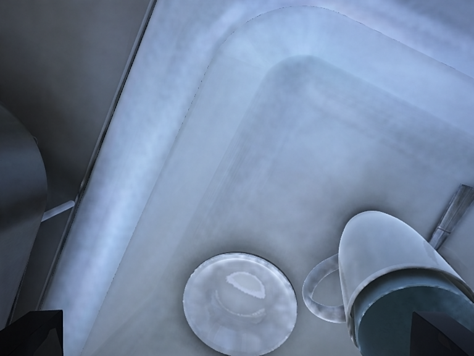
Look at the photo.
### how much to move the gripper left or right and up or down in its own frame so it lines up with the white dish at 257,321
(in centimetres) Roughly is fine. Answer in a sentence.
The alignment correction needed for the white dish at 257,321 in the gripper frame is 3 cm right and 17 cm down.

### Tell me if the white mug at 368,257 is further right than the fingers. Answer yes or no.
Yes.

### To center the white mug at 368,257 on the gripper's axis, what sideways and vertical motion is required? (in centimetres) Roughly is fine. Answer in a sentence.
To center the white mug at 368,257 on the tool axis, the gripper moves 11 cm right and 4 cm down.

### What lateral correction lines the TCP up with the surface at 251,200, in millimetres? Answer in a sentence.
The arm's lateral step to align the jaws with the surface at 251,200 is 18 mm right.

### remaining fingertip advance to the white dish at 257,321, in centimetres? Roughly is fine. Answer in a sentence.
For the fingertips to be even with the white dish at 257,321, the arm must advance 34 cm.

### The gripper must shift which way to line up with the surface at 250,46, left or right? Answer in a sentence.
For alignment with the surface at 250,46, the direction of travel is right.

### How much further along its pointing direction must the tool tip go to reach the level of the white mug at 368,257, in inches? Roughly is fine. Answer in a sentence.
The axial distance from the jaws to the white mug at 368,257 is 8 in.

